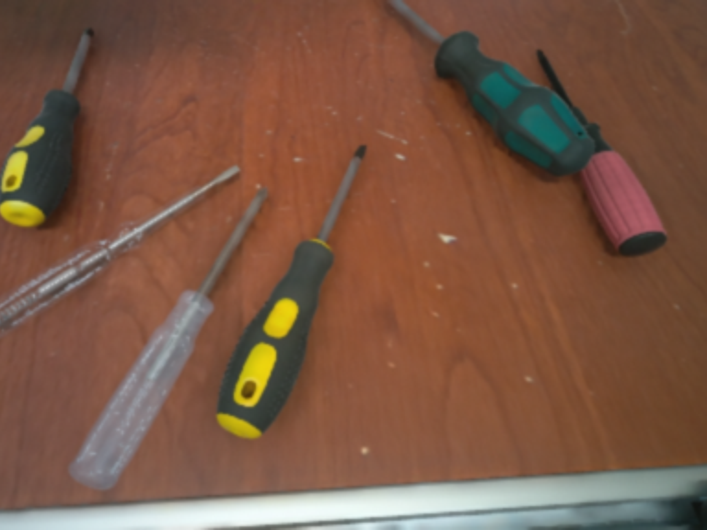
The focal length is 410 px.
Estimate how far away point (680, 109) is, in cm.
25.8
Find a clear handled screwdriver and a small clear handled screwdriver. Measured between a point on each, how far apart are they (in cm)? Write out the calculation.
Clear handled screwdriver: pixel (129, 400), depth ≈ 14.5 cm
Small clear handled screwdriver: pixel (35, 288), depth ≈ 16.7 cm
Difference in the image plane ≈ 6.2 cm
Depth difference = 16.7 − 14.5 = 2.2 cm
Straight-line distance = √(difference in the image plane² + depth difference²) = √(6.2² + 2.2²) = 6.6 cm
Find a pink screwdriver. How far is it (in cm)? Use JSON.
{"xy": [621, 205], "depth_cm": 19.4}
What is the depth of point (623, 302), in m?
0.192
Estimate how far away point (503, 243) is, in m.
0.205
